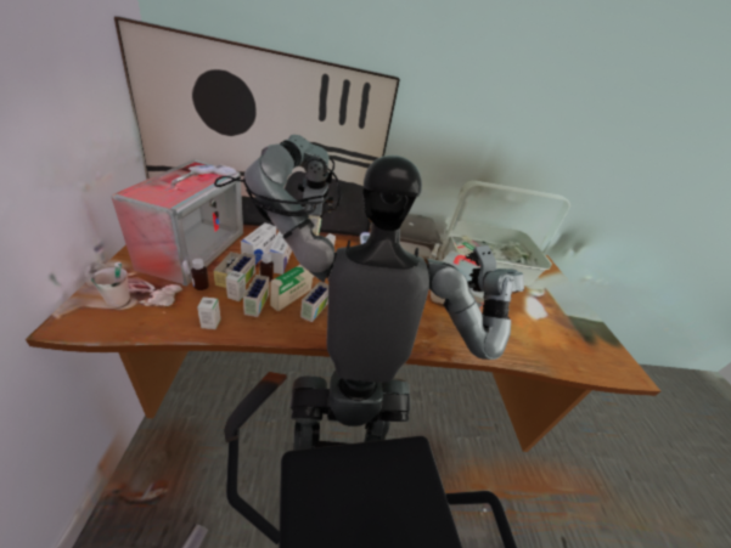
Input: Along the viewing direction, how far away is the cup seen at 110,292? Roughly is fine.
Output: 85 cm
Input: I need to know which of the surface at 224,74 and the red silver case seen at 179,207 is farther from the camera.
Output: the surface at 224,74
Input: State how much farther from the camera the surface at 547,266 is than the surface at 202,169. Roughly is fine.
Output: 22 cm
